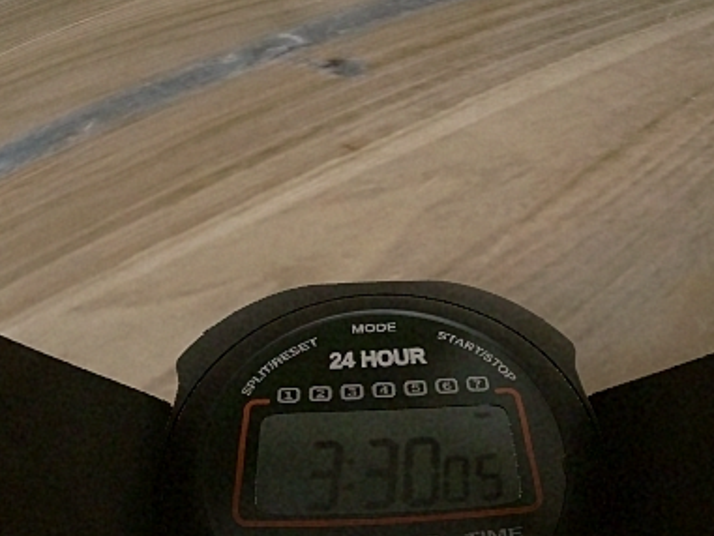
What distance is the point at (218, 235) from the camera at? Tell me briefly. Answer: That's 15.5 cm.
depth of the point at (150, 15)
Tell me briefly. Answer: Looks like 25.2 cm.
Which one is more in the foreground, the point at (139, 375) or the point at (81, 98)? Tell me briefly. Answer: I'd say the point at (139, 375).
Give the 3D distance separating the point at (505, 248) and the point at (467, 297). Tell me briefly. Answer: About 6.1 cm.
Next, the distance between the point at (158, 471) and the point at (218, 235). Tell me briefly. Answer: Close to 9.0 cm.
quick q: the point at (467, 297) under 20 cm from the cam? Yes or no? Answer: yes
